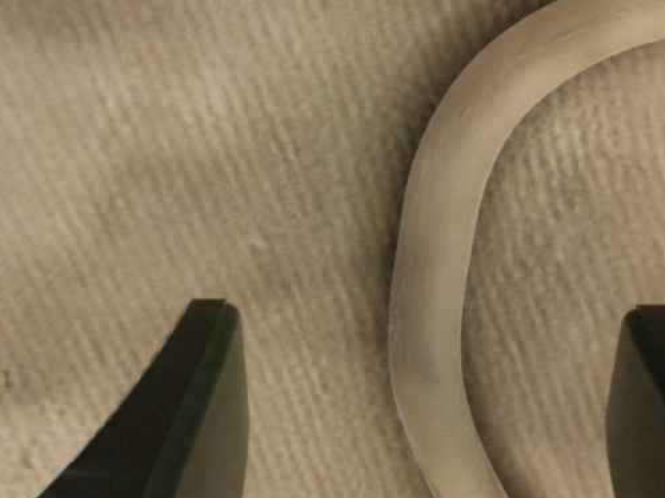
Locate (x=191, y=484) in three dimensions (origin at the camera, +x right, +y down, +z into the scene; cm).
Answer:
(-1.4, 2.3, 10.7)

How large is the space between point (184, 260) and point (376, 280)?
0.036m

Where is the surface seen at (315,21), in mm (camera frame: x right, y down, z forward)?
(-3, -40, 190)

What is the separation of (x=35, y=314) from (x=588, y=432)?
106 millimetres

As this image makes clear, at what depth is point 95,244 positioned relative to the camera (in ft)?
0.654

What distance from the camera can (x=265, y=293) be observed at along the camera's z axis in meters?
0.206

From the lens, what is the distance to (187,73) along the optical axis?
0.630ft

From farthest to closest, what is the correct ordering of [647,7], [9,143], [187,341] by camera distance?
[9,143], [647,7], [187,341]

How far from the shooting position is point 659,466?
115 millimetres

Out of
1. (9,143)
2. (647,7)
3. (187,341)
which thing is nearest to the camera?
(187,341)

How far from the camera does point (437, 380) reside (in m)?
0.190

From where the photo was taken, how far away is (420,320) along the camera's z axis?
18.8 cm

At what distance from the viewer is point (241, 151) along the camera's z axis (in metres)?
0.198

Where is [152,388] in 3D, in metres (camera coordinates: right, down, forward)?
(-0.019, 0.014, 0.114)

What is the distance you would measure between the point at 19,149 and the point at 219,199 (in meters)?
0.036

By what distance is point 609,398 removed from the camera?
0.137 m

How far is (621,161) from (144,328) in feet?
0.308

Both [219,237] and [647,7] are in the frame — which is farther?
[219,237]

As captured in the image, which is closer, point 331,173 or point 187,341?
point 187,341

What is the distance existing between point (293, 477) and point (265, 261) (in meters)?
0.045

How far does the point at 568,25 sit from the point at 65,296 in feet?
0.334

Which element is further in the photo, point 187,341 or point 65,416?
point 65,416

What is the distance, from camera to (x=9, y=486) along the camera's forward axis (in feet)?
0.681
